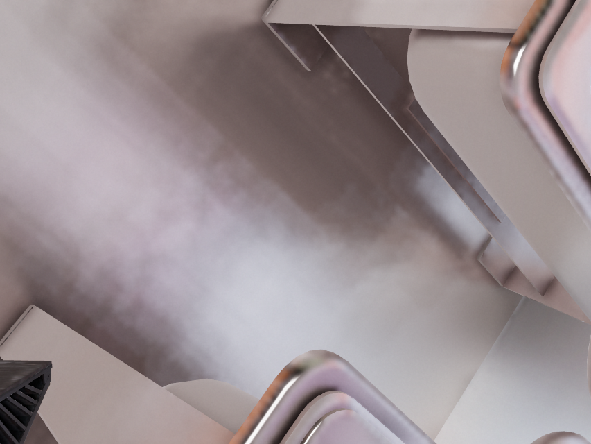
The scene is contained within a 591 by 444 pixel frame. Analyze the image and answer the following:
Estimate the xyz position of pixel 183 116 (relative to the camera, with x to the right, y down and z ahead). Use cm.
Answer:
(-5.7, -5.4, 37.7)

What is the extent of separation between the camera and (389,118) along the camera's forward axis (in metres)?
0.461

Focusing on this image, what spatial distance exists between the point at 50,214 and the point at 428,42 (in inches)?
7.44

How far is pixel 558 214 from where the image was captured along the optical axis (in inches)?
12.66

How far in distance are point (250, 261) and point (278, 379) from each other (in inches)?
9.03

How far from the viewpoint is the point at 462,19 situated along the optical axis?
0.271 meters

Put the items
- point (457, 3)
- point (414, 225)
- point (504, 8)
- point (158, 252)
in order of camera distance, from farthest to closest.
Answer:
point (414, 225) → point (158, 252) → point (457, 3) → point (504, 8)

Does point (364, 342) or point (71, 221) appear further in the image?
point (364, 342)

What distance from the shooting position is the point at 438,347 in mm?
535

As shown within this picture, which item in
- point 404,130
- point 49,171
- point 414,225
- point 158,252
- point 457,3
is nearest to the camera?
point 457,3

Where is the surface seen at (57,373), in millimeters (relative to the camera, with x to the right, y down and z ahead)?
(-94, 60, 292)

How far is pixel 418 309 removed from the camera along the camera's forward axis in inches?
20.21

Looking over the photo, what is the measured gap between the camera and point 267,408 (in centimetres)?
18.9

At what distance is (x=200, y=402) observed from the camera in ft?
0.806

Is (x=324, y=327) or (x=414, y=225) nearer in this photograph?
(x=324, y=327)

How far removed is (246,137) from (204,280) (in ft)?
0.267

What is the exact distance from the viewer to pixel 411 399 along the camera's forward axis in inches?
20.83

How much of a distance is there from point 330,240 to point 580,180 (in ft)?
0.716

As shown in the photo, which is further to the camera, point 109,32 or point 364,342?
point 364,342

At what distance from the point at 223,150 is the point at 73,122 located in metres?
0.083

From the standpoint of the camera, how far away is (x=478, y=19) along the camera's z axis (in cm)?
26.5

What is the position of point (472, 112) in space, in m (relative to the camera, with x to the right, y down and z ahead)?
(0.069, -0.043, 0.288)

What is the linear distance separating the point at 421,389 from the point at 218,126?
26.0 cm
